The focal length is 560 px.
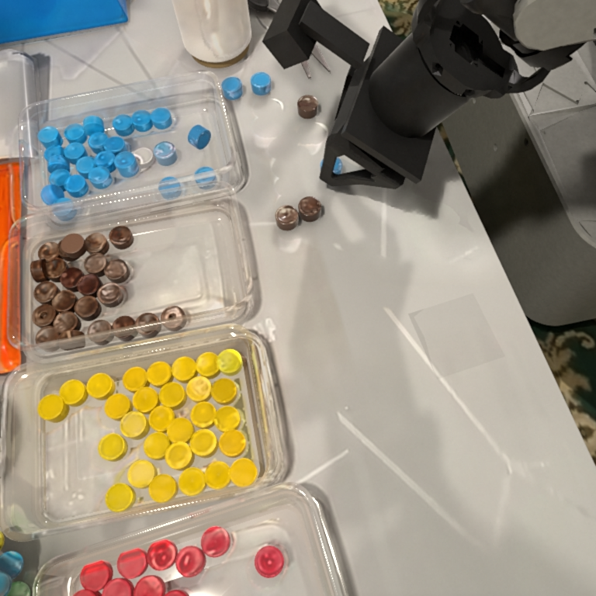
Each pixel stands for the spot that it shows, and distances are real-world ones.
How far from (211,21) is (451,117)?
1.431 ft

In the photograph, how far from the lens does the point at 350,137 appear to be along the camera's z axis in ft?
1.211

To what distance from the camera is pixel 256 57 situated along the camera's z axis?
1.831 feet

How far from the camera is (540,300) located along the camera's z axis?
676mm

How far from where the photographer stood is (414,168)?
38.5 cm

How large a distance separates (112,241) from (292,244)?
5.91 inches

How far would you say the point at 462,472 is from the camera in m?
0.390

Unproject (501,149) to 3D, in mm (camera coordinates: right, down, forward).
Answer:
(249, -182, 679)

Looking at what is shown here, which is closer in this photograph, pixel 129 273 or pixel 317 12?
pixel 317 12

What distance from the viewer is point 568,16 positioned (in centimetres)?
26.0

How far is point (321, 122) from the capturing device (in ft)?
1.713

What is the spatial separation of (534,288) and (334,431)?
0.387m

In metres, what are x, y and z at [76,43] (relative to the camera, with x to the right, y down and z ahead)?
(-0.229, -0.263, 0.574)

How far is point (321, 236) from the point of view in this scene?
1.547 feet

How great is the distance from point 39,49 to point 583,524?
0.646 m

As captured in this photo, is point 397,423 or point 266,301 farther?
point 266,301

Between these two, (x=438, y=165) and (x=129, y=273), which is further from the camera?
(x=438, y=165)
